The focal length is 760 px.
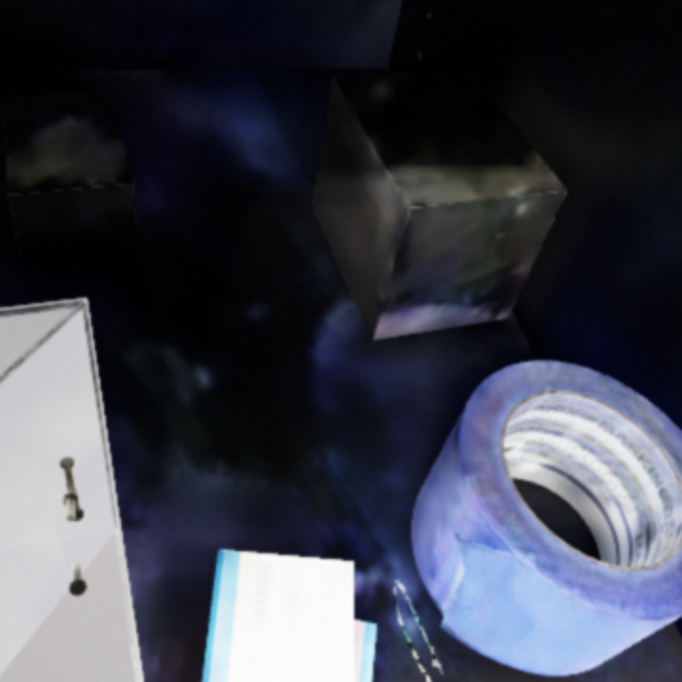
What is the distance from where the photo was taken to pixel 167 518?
1.160 feet

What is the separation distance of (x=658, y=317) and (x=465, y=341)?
12.5 cm

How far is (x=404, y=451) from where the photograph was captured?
0.40m

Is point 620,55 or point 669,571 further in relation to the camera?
point 620,55

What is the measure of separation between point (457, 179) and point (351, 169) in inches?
2.78

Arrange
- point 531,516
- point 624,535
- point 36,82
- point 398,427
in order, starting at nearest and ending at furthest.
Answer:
1. point 531,516
2. point 624,535
3. point 398,427
4. point 36,82

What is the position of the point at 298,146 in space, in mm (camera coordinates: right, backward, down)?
(-32, -559, -145)

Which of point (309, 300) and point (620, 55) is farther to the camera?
point (309, 300)

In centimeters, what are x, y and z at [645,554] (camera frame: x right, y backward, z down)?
(12.8, -33.4, 9.0)

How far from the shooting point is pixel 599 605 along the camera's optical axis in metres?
0.28

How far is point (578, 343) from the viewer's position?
41.6 centimetres

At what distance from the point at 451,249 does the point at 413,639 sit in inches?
7.55

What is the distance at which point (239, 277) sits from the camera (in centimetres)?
46.2

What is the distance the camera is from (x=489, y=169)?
0.40 m

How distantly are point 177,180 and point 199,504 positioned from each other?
246mm

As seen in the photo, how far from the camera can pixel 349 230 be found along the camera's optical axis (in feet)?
1.48

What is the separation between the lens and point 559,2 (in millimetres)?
402

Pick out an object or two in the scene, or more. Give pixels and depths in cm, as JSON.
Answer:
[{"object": "dark box", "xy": [389, 179], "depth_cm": 38.6}, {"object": "blue tape roll", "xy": [529, 614], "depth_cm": 29.8}]
